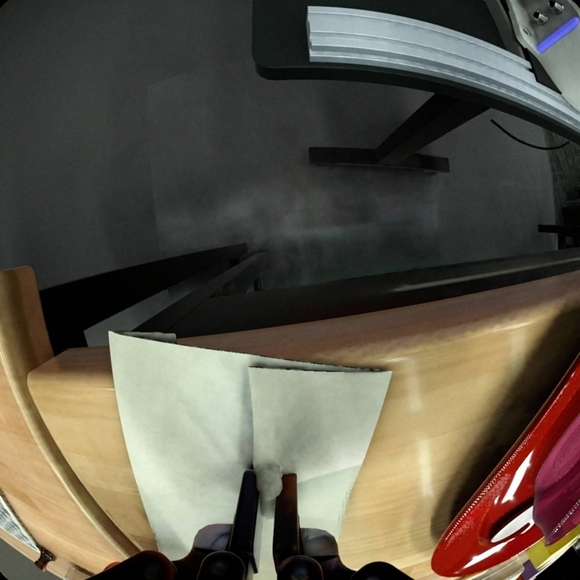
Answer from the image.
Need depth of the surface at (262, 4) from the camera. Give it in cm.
16.7
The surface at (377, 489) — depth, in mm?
100
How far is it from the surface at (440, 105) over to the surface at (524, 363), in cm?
56.2
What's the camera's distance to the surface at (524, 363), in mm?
89
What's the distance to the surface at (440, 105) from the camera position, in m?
0.420
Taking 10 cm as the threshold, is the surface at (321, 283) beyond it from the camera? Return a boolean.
true
